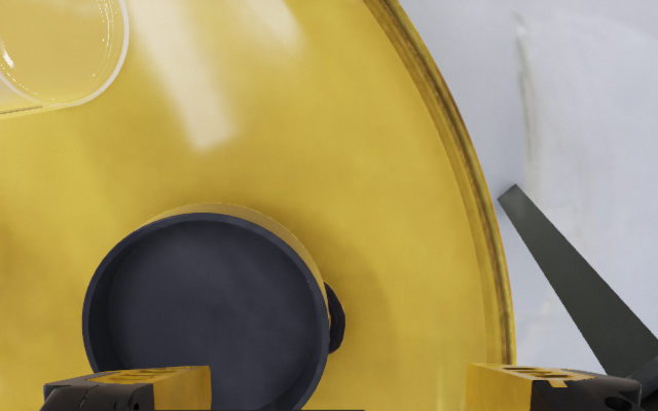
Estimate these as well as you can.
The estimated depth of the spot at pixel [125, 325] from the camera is 261 millimeters.
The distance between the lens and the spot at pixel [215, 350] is 267 millimeters.
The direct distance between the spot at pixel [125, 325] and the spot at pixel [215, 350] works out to 38 millimeters.
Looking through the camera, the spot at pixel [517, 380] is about 165 millimeters away.
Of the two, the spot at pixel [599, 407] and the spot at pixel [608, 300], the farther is the spot at pixel [608, 300].
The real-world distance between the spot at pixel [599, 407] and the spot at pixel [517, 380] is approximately 26 millimeters.
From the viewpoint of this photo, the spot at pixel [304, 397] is 249 millimeters away.
